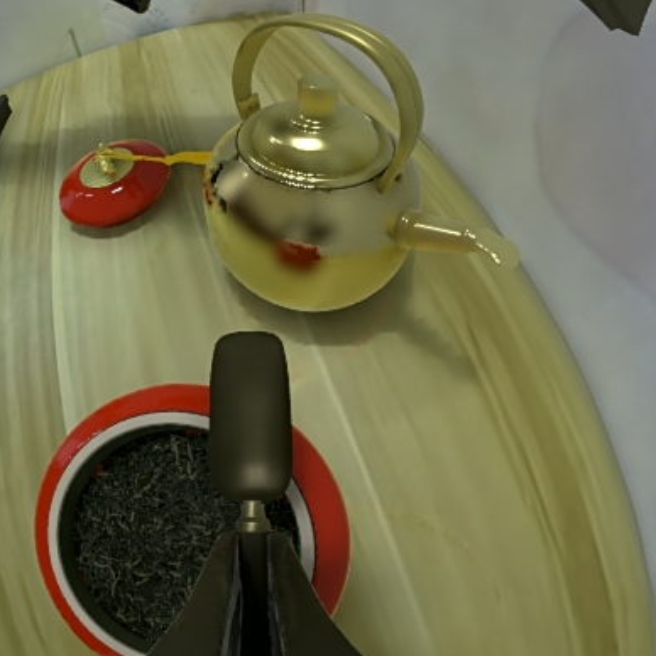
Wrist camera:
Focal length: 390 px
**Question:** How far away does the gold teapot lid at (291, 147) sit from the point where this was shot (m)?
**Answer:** Approx. 0.167 m

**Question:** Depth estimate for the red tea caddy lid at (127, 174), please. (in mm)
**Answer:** Approx. 255 mm

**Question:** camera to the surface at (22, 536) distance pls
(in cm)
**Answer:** Approx. 16.7 cm

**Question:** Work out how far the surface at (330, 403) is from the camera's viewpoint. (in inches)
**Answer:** Approx. 9.1 in

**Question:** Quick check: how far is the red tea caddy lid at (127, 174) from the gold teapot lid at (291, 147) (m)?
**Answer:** Approx. 0.167 m

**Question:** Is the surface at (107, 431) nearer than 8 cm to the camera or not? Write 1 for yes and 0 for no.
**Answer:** 0

